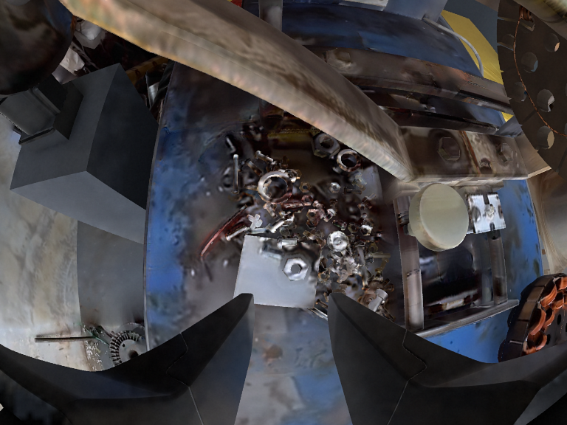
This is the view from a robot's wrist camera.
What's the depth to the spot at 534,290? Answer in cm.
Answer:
About 13 cm.
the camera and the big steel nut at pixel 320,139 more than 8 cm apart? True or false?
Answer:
True.
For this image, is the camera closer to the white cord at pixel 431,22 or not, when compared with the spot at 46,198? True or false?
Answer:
False.
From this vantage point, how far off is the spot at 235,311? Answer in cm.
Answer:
About 6 cm.
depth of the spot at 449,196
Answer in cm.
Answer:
About 11 cm.
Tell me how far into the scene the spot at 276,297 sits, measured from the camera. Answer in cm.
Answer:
About 14 cm.
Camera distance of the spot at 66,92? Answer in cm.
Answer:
About 17 cm.
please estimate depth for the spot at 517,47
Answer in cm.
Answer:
About 7 cm.
